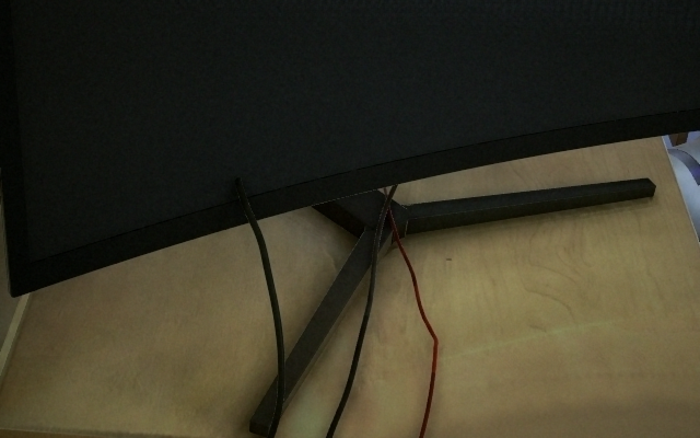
Q: From the viewpoint of this shot, is the black cable at 336,416 under 700 mm away?
A: no
Q: how far is the surface at 131,336 from the black cable at 336,416 in real life
Answer in mm.
A: approx. 183 mm
Q: What's the depth to the surface at 93,428, in mm?
A: approx. 938 mm
